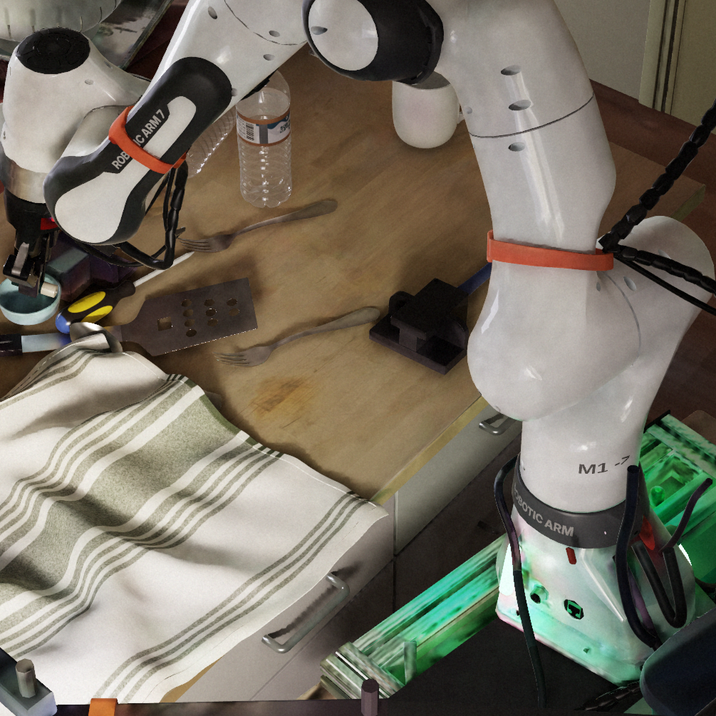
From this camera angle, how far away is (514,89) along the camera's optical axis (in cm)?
163.2

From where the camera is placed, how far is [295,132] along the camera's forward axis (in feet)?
8.118

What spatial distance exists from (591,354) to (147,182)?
0.452 metres

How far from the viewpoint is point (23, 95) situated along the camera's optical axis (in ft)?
6.318

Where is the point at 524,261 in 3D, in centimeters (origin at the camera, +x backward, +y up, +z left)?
(-167.7, 8.0, -13.8)

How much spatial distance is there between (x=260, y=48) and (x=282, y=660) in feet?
2.216

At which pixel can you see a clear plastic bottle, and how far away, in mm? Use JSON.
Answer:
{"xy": [256, 120], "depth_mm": 2271}

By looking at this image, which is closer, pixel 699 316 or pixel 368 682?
pixel 368 682

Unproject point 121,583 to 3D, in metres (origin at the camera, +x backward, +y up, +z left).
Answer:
(-1.915, -0.214, 0.224)

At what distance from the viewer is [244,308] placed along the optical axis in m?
2.207

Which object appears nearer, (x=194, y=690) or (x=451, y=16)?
(x=451, y=16)

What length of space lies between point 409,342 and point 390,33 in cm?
60.6

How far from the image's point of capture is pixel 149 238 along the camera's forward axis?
2.330 meters

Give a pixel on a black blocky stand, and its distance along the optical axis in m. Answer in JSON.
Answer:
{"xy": [405, 329], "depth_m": 2.158}

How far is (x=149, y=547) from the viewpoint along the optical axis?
6.424ft

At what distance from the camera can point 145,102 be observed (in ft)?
5.922

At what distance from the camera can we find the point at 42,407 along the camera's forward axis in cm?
209.8

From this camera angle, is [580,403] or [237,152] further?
[237,152]

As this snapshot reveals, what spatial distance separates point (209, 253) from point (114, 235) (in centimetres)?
40.9
